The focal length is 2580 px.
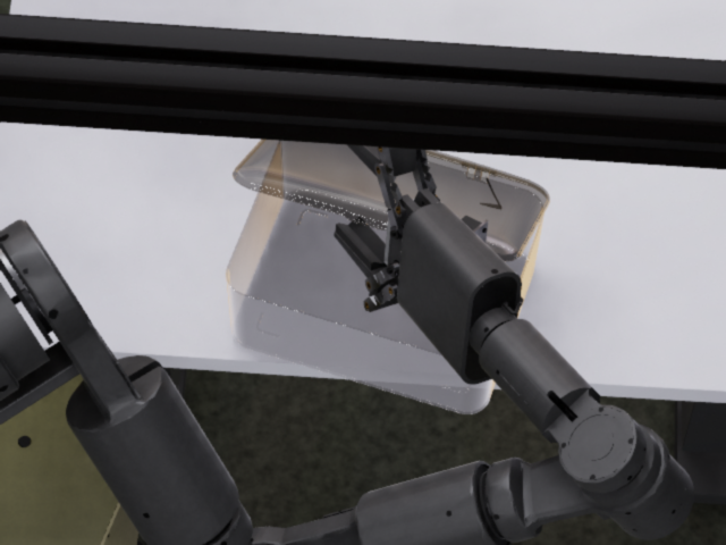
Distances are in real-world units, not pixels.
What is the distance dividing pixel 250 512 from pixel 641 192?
30.46 inches

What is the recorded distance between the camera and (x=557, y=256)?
2201 millimetres

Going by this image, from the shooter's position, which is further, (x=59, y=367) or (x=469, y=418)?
(x=469, y=418)

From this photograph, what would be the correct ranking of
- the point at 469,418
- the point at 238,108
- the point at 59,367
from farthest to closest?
the point at 469,418, the point at 59,367, the point at 238,108

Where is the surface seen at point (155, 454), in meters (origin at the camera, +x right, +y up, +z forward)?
(-0.135, -0.119, 1.689)

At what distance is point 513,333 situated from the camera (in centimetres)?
178.3

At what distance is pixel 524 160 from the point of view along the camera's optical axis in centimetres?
224.8

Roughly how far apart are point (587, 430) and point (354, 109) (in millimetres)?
545

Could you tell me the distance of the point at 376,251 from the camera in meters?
1.952

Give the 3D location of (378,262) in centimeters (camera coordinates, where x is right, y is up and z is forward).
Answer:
(1.2, 0.7, 193.9)

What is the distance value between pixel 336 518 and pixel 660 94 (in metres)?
0.650

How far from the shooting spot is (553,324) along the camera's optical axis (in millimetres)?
2168

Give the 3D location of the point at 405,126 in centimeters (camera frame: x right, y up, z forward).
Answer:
(2.1, 7.1, 126.1)

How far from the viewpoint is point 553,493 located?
1.768 m

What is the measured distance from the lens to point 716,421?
2780 mm

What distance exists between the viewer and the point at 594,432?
172.8 centimetres

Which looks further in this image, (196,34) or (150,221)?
(150,221)

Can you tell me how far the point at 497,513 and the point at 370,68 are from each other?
58.0cm

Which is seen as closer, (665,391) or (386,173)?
(386,173)

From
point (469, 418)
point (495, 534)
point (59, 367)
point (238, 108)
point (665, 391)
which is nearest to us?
point (238, 108)

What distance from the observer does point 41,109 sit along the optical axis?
1.263m

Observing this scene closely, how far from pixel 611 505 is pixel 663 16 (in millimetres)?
710

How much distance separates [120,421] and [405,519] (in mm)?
232
